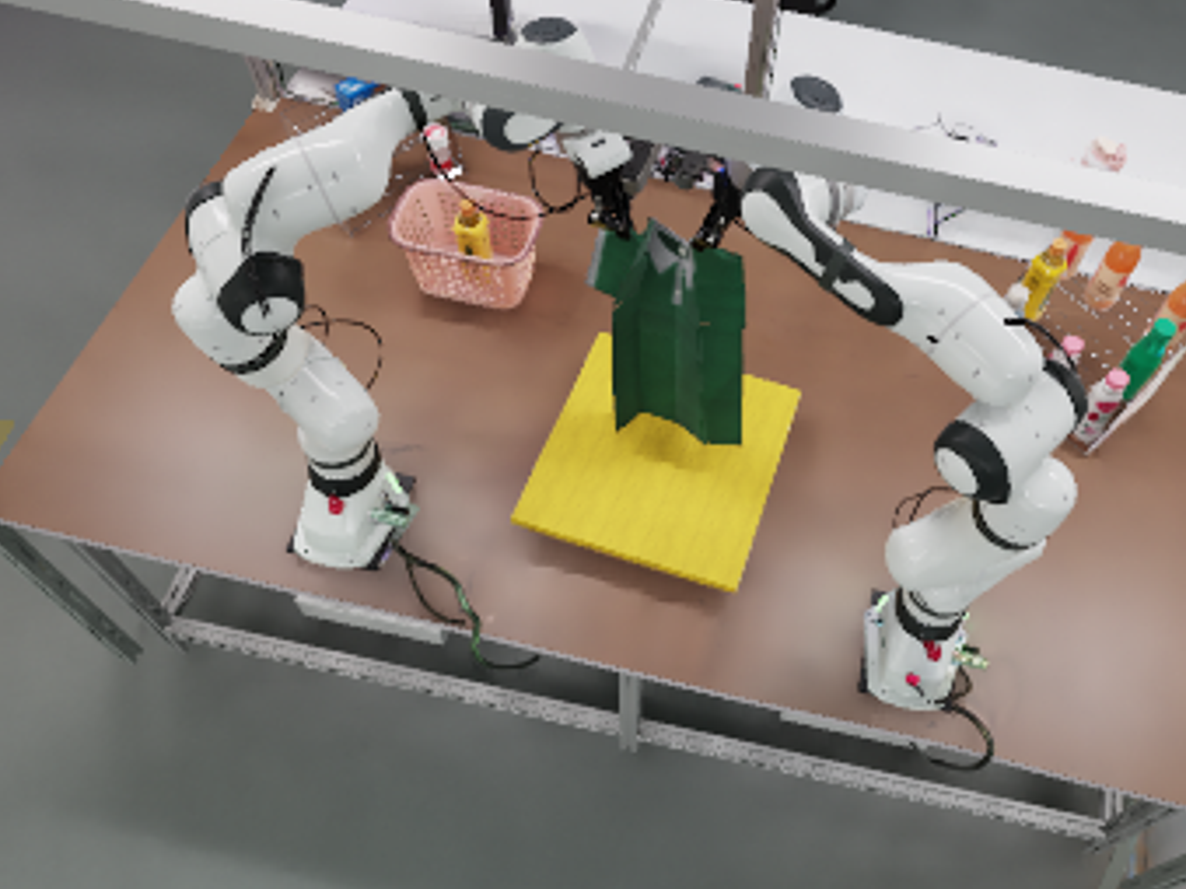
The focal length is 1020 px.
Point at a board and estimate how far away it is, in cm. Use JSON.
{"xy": [627, 516], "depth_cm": 186.1}
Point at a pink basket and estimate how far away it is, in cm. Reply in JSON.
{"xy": [449, 281], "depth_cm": 211.6}
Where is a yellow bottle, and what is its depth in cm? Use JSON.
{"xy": [1040, 281], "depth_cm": 205.7}
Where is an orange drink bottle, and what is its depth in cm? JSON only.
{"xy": [1100, 285], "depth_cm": 204.2}
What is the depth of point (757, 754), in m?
2.316
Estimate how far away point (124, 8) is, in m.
0.781
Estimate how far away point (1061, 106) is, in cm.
272.1
